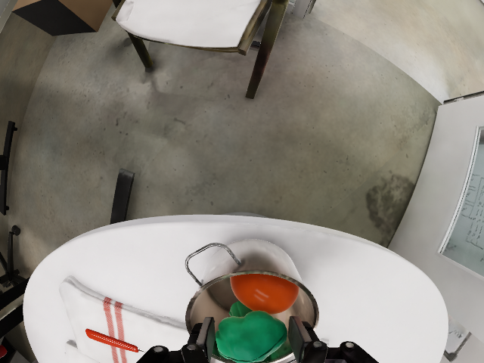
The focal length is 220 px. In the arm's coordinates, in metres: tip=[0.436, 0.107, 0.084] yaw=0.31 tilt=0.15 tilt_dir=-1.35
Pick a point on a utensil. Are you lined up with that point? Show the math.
Utensil: pixel (109, 342)
Going straight down, the gripper lands at: (250, 302)
Error right in the image ≈ -0.177 m
Error up in the image ≈ -0.102 m
Image right, in the arm's axes = (cos(yaw), sin(yaw)) = (cos(0.31), sin(0.31)) = (0.952, 0.305)
Image up, in the arm's axes = (-sin(yaw), cos(yaw)) = (-0.305, 0.952)
Move = error right × image right + error up × image up = -0.177 × (0.952, 0.305) + (-0.102) × (-0.305, 0.952) = (-0.137, -0.151) m
Goal = tip + move = (0.436, 0.107) + (-0.137, -0.151) = (0.299, -0.044) m
Distance to move = √((-0.137)² + (-0.151)²) = 0.204 m
Lined up (within 0.02 m)? 0.204 ≥ 0.02, so no
